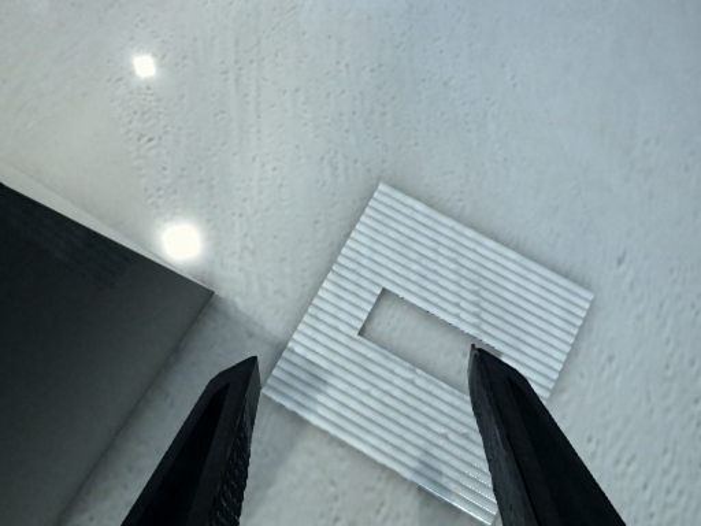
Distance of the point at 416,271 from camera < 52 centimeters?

yes

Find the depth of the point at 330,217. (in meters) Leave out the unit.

0.251

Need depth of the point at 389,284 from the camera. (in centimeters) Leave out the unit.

24.0

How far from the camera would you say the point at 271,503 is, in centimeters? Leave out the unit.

22.3

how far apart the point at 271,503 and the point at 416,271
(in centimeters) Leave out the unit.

13.3

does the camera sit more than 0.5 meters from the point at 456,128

no

